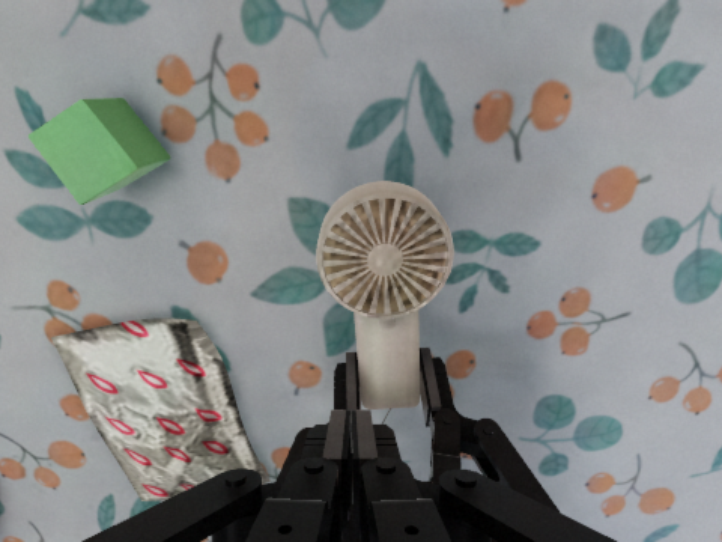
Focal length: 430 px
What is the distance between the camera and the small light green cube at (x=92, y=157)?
19.6 centimetres

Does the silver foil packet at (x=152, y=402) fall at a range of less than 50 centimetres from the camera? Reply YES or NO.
YES

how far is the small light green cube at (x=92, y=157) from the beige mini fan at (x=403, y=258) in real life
15.3 centimetres

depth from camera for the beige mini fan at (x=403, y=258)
19.9 centimetres

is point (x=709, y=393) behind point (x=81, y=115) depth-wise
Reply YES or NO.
YES

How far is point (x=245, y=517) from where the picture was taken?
9.4 centimetres

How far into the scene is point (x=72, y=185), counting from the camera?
20.0 centimetres

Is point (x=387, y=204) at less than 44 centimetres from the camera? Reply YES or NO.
YES

